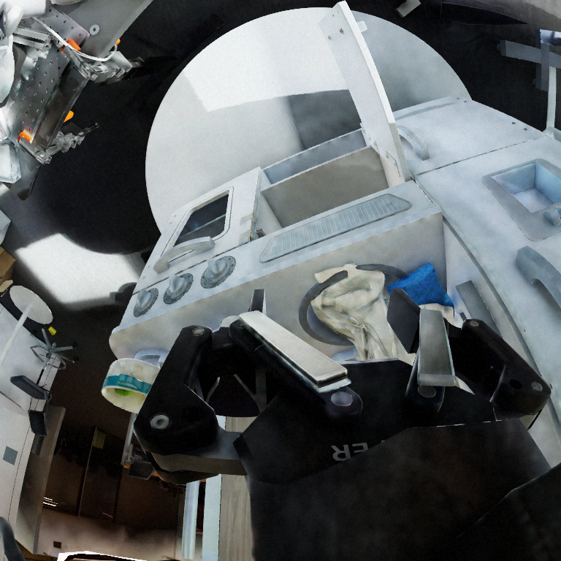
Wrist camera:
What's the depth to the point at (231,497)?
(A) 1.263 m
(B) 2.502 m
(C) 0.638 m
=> A
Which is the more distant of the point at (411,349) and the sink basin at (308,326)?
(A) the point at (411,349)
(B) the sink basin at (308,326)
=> B
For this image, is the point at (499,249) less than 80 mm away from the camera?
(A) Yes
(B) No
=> B
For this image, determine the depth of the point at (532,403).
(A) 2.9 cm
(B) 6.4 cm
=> B
